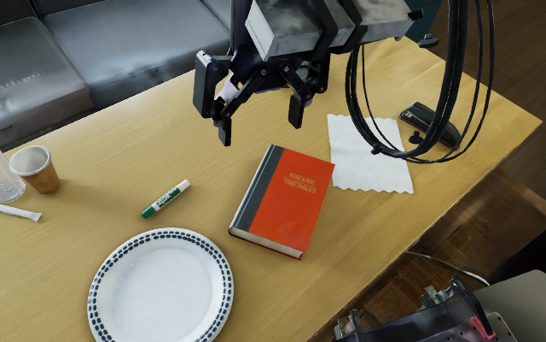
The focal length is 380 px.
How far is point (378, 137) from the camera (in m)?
0.99
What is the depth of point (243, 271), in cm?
75.5
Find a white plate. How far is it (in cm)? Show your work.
Pixel: (144, 289)
Endpoints: (92, 284), (233, 284)
Apparent size = 233 − 92 = 141 px
Actual size ≈ 26.2 cm
Distance = focal length × actual size / apparent size = 380 × 26.2 / 141 = 70.6 cm
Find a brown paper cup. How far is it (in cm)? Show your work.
Pixel: (34, 164)
Endpoints: (27, 182), (50, 153)
Apparent size = √((50 − 27)² + (182 − 153)²) = 37 px
Actual size ≈ 7.4 cm
Distance = focal length × actual size / apparent size = 380 × 7.4 / 37 = 76.0 cm
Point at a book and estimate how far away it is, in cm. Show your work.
Pixel: (291, 213)
Endpoints: (249, 187), (319, 213)
Apparent size = √((319 − 249)² + (213 − 187)²) = 75 px
Actual size ≈ 16.0 cm
Distance = focal length × actual size / apparent size = 380 × 16.0 / 75 = 81.1 cm
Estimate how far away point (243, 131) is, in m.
0.98
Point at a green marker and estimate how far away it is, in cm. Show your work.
Pixel: (173, 191)
Endpoints: (142, 216), (188, 181)
Apparent size = √((188 − 142)² + (216 − 181)²) = 58 px
Actual size ≈ 12.4 cm
Distance = focal length × actual size / apparent size = 380 × 12.4 / 58 = 81.2 cm
